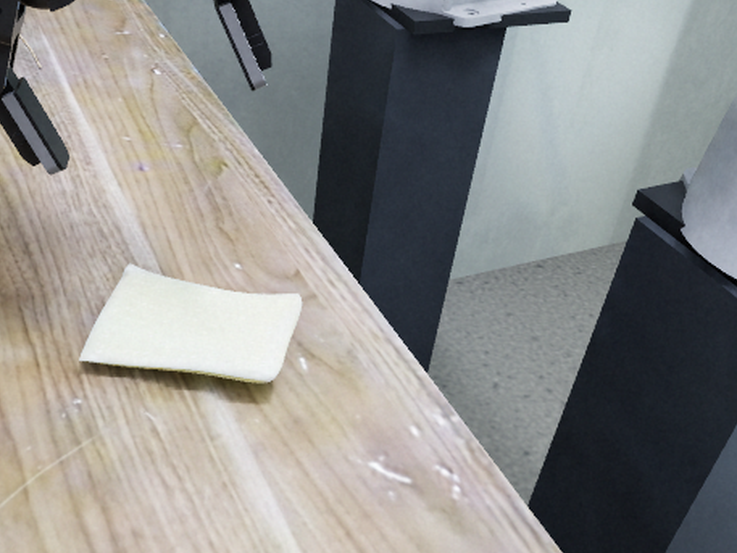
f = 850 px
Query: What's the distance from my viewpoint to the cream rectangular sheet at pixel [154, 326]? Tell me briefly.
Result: Estimated at 447 millimetres.
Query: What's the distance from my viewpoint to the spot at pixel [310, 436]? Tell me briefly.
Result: Estimated at 414 millimetres.
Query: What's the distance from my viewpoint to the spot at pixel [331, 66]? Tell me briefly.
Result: Estimated at 1015 millimetres.
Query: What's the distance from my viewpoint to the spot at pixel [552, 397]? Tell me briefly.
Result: Estimated at 1736 millimetres.
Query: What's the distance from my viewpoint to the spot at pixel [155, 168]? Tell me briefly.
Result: Estimated at 593 millimetres.
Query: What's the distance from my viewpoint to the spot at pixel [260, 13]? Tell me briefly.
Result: Estimated at 1405 millimetres.
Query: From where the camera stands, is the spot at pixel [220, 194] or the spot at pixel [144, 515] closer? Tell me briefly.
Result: Should be the spot at pixel [144, 515].
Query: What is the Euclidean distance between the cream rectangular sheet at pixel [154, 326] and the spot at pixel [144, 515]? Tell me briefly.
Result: Approximately 112 millimetres.
